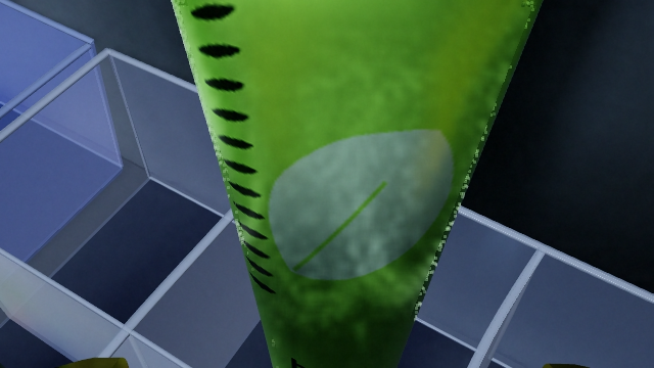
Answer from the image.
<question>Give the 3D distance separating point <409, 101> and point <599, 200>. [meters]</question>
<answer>I'd say 0.069 meters.</answer>
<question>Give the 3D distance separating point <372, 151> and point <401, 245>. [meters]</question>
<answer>I'd say 0.021 meters.</answer>
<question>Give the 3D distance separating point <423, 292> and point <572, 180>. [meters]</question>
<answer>I'd say 0.039 meters.</answer>
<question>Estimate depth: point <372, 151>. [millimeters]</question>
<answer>Approximately 84 millimeters.</answer>
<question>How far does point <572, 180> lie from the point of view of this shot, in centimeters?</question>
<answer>About 12.9 centimeters from the camera.</answer>
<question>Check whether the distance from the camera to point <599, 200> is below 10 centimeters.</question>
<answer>No</answer>
